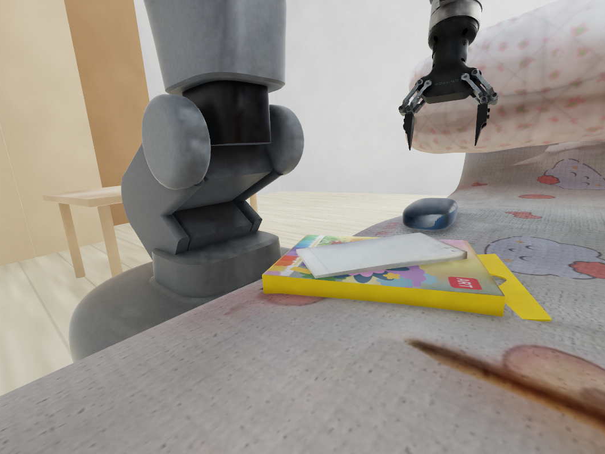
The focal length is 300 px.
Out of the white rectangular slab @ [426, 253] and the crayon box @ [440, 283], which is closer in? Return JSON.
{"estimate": "crayon box"}
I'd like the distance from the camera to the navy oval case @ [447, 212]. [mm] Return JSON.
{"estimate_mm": 405}
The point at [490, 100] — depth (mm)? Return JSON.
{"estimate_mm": 461}
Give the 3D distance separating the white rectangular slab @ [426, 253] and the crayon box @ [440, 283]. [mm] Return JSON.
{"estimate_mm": 48}
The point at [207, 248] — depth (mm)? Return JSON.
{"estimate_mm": 592}
